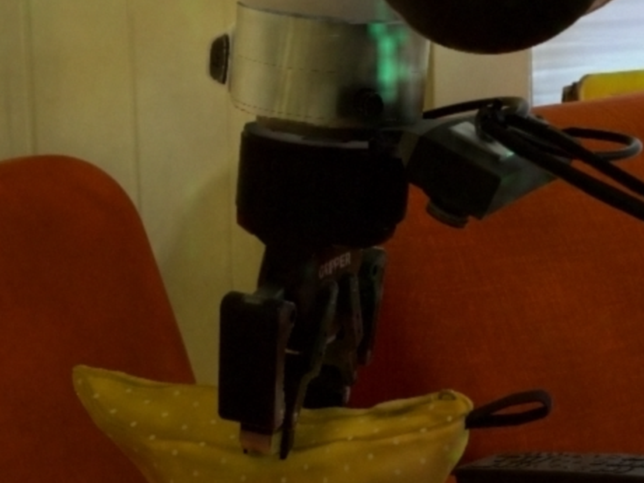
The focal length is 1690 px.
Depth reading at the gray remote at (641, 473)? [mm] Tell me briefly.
949 mm.

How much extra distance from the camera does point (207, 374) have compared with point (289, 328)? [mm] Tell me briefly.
About 545 mm.

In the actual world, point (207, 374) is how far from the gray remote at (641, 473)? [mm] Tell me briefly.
Estimated: 422 mm.

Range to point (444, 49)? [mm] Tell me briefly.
Somewhere near 1364 mm.

